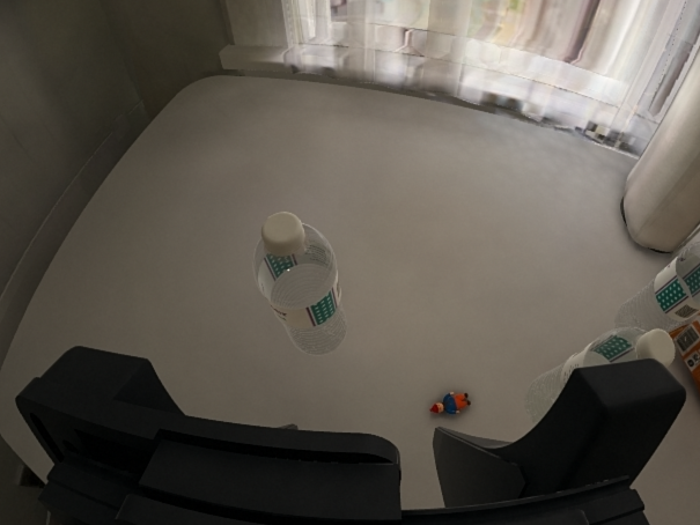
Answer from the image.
Can you tell how far the surface at column 125, row 84 is from the camera? A rough figure will do. Spell it out. -> Eighty-six centimetres
So how far away from us is the surface at column 677, row 155 in this picture? A rough figure will do. Spell it out. -> Thirty-one centimetres
What is the true 3D distance from the surface at column 677, row 155 to the surface at column 125, row 84? A rough figure will do. Spell it out. -> One hundred twenty-six centimetres
Distance of the water bottle at column 306, row 307 from the lens? A rough figure will do. Spell it out. -> Twenty-seven centimetres
